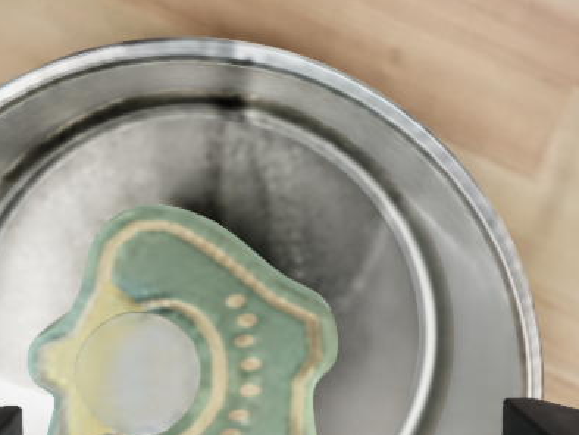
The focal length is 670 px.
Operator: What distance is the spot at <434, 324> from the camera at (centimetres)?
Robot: 12.1 centimetres
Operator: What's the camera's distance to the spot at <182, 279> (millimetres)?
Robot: 92 millimetres
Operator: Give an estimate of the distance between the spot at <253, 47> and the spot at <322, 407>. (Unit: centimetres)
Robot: 6.7 centimetres
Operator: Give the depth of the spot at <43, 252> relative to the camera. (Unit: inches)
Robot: 4.5 inches
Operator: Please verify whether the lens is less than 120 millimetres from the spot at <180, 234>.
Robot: Yes
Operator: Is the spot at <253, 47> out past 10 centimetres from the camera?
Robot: No
